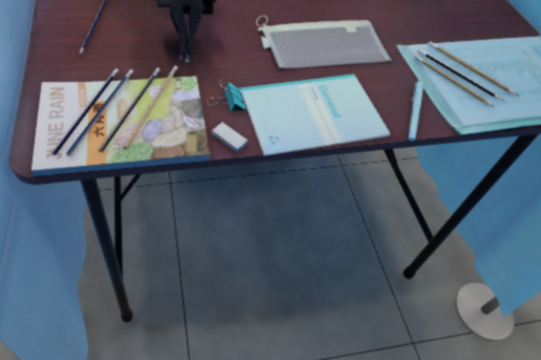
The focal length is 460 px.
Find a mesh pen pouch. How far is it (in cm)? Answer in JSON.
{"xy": [325, 42], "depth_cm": 86.7}
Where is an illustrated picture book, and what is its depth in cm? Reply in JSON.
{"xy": [64, 104], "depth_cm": 69.5}
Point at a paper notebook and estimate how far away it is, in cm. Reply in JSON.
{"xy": [345, 105], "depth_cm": 76.1}
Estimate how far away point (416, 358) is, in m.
1.222
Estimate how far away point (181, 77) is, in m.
0.760
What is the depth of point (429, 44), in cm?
88.9
